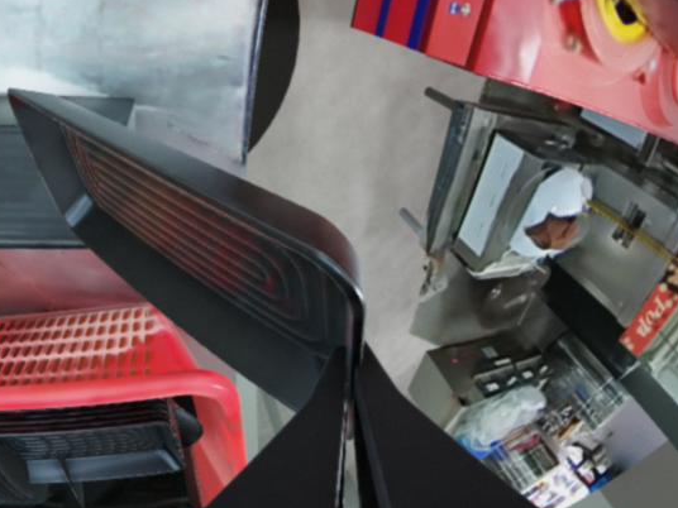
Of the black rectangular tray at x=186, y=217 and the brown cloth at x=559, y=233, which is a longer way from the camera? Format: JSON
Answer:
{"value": "brown cloth"}
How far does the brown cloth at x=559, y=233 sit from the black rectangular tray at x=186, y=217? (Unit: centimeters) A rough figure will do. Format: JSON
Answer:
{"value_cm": 112}
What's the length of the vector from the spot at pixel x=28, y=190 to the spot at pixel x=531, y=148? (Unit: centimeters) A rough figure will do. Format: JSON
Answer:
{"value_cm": 115}
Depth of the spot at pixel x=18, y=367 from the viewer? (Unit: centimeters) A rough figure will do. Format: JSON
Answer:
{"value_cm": 28}
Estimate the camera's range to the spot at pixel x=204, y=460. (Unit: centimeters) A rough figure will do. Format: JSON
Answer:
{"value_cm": 57}
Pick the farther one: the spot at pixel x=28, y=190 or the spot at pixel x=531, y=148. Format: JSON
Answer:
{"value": "spot at pixel x=531, y=148"}
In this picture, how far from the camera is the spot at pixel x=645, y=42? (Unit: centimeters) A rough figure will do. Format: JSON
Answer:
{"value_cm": 45}
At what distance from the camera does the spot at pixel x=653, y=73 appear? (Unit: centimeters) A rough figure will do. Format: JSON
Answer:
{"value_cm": 50}
